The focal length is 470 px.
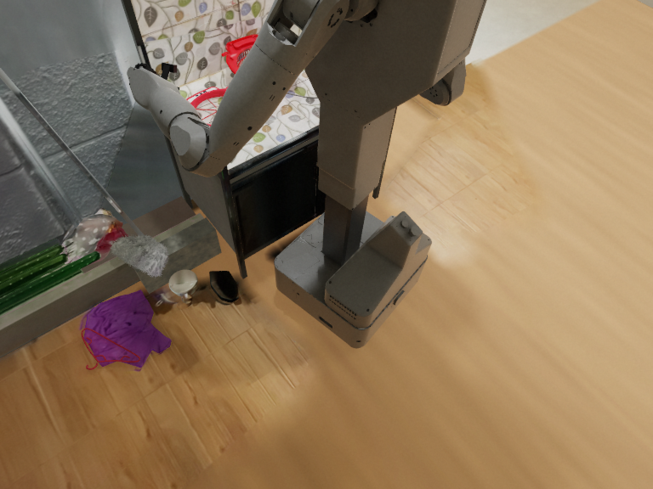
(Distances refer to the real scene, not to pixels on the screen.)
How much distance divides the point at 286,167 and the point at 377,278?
556 millimetres

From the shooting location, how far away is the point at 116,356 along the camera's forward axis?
6.404ft

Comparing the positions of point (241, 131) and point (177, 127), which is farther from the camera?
point (177, 127)

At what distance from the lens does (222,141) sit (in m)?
1.056

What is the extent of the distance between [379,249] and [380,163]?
329mm

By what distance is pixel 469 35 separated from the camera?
3.585 feet

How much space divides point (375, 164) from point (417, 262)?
1.786 feet

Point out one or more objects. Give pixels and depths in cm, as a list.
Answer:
- black slipper [223,286]: 215.5 cm
- purple cloth [134,309]: 207.5 cm
- red spoked ring [211,92]: 184.0 cm
- black cabinet [271,198]: 191.6 cm

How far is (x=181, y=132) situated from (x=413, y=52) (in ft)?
1.848

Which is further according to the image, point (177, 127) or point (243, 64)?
point (177, 127)

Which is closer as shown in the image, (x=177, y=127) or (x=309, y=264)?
(x=177, y=127)

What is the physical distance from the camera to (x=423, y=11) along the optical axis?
0.965 meters

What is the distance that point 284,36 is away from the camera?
966 mm

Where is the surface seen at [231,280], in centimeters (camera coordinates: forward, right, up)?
(217.4, -43.7, -16.7)

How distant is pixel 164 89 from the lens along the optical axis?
1.257m

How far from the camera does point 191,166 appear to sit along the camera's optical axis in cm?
110.7

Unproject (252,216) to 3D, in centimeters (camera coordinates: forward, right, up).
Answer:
(191.5, -30.2, 11.6)

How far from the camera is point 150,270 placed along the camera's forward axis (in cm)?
189.8
